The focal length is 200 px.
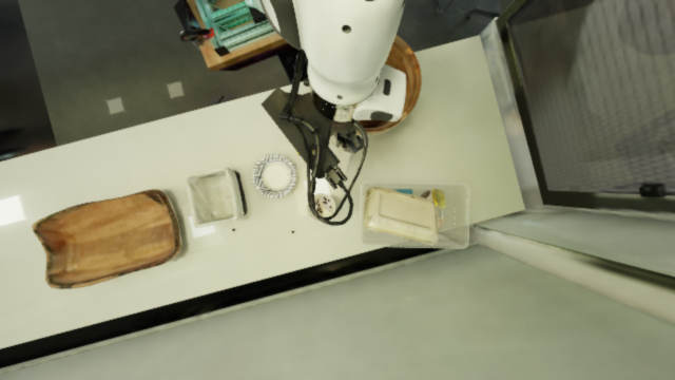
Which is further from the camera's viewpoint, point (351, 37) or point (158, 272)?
point (158, 272)

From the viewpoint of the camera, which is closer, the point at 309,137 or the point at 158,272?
the point at 309,137

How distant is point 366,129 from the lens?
1.948 feet

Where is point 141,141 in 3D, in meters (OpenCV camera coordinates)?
(-0.707, -0.173, 0.739)

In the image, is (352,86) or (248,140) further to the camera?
(248,140)

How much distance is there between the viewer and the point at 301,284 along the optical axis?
0.93 meters

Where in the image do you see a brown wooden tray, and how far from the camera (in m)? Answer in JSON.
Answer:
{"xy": [102, 245], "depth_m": 0.728}

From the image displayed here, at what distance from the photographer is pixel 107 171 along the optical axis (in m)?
0.74

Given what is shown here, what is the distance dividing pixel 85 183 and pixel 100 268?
312 millimetres

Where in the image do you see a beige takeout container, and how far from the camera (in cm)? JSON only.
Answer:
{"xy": [410, 225], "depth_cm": 59.8}

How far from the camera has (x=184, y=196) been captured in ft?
2.42

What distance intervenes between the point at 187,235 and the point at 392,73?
2.751ft

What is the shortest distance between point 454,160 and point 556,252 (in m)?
0.38

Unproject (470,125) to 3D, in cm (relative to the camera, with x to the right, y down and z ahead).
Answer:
(48.1, -23.4, 73.7)

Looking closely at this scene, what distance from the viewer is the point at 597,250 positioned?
1.339 feet

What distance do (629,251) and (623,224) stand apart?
16.7 centimetres

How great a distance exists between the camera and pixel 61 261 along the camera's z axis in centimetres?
70.4

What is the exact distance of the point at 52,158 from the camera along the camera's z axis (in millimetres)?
739

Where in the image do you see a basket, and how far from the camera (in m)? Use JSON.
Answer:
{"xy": [206, 206], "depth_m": 0.711}

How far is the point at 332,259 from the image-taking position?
0.74 m
